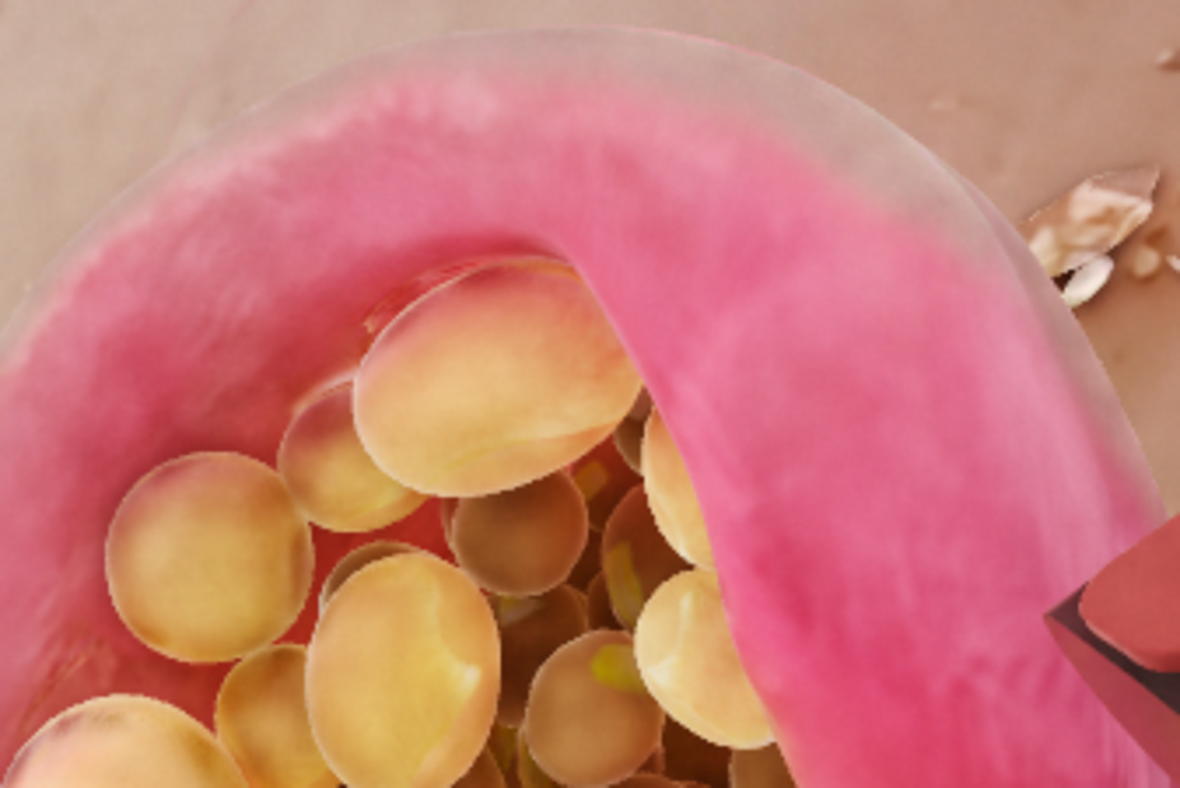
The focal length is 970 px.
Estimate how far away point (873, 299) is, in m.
0.170
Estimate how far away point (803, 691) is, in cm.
17.5
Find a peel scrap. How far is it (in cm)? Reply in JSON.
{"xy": [1059, 229], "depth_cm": 55.3}
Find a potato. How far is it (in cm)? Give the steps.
Location: (477, 358)
Edges: (440, 287), (536, 479)
Span in the image = sqrt((536 - 440)^2 + (479 - 287)^2) = 215 px
Real span ≈ 5.9 cm
Depth = focal length * real span / span in the image = 970 * 5.9 / 215 = 26.6 cm
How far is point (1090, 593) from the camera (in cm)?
12.0
